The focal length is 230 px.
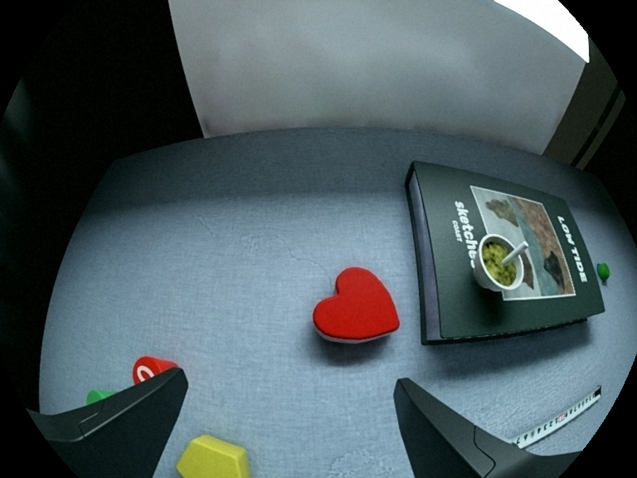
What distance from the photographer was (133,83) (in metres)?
0.23

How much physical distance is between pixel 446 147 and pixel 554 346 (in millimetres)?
283

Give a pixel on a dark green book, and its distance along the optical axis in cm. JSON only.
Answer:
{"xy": [566, 271], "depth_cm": 13.4}

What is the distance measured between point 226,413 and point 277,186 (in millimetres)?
205

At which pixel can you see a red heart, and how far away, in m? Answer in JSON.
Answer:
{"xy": [357, 305], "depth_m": 0.143}

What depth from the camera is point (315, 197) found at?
8.63 inches

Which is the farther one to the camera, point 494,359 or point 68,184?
point 68,184

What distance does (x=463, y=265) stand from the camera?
14.3 cm

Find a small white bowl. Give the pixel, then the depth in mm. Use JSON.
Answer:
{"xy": [503, 261], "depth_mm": 120}

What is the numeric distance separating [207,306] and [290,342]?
70 mm

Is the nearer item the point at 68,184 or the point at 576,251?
the point at 576,251

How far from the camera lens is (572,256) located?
142 millimetres

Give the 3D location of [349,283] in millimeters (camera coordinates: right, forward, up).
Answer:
(21, 151, -29)

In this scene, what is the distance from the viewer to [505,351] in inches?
5.30

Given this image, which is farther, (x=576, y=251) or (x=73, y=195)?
(x=73, y=195)

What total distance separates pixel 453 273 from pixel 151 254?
0.26 meters

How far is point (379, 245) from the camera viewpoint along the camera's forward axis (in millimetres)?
191

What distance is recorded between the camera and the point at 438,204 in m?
0.17

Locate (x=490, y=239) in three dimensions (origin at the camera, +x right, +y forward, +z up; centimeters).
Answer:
(11.8, 13.0, 0.0)

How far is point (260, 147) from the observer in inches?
10.48
